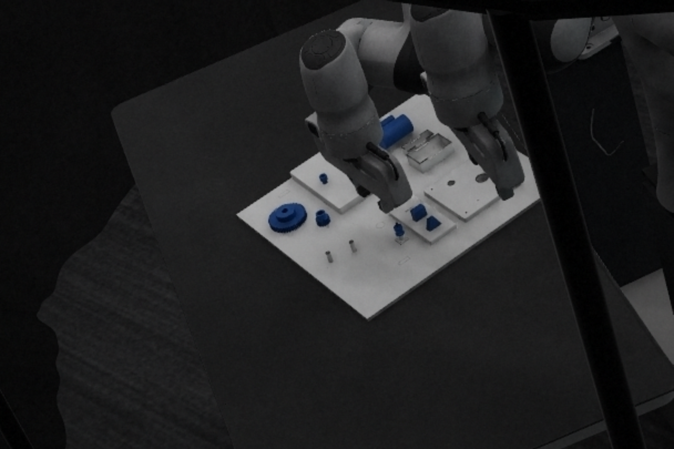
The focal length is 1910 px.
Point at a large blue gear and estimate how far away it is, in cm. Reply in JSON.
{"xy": [284, 224], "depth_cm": 303.5}
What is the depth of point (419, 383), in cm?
269.7
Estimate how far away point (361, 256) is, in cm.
293.2
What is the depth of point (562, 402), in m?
2.58
